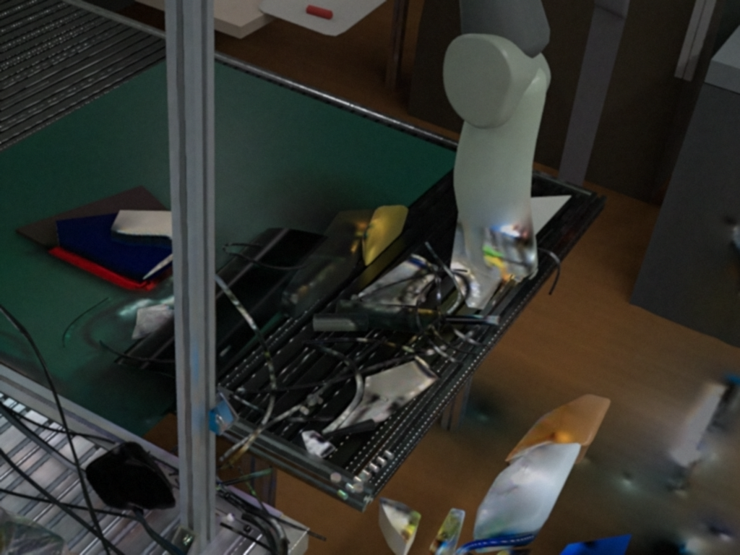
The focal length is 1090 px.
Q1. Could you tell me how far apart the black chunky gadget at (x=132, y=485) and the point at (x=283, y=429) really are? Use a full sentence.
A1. The Euclidean distance from the black chunky gadget at (x=132, y=485) to the point at (x=283, y=429) measures 1.0 ft.

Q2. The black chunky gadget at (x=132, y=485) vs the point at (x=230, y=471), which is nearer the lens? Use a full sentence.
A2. Of the black chunky gadget at (x=132, y=485) and the point at (x=230, y=471), nearest the camera position is the black chunky gadget at (x=132, y=485).

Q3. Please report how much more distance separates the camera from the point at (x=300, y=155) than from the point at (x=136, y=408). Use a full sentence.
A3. The point at (x=300, y=155) is farther from the camera than the point at (x=136, y=408) by 1.9 ft.

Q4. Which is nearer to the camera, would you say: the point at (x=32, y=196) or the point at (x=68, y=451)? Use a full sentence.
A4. Comparing the point at (x=32, y=196) with the point at (x=68, y=451), the nearer to the camera is the point at (x=68, y=451).

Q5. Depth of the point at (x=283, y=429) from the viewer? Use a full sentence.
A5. The depth at the point at (x=283, y=429) is 5.1 ft.

